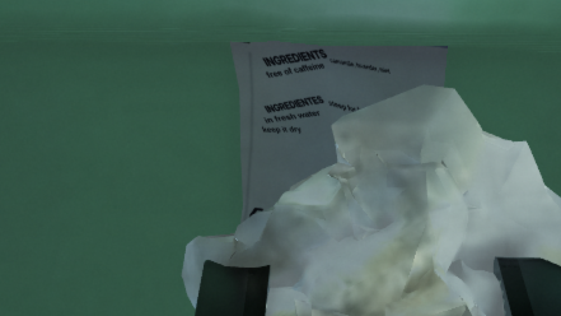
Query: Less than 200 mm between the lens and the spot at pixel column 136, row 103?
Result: nope
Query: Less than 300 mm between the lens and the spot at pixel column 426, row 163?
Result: yep
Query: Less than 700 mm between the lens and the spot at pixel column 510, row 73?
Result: yep
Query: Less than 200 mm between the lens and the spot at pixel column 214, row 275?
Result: yep
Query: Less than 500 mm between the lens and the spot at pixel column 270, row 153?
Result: yep
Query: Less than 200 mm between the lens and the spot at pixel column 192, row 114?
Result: nope
